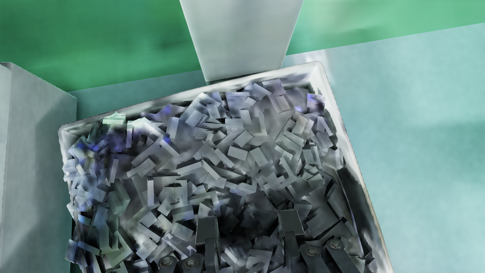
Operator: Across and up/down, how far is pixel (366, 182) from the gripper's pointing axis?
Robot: right by 8cm and down by 3cm
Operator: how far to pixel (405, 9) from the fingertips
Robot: 20cm
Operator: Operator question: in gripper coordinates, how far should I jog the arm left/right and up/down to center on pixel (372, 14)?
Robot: right by 10cm and up by 7cm
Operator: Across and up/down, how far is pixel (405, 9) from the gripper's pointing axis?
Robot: right by 12cm and up by 7cm
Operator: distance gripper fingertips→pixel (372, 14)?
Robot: 18cm
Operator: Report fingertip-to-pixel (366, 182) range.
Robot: 11cm
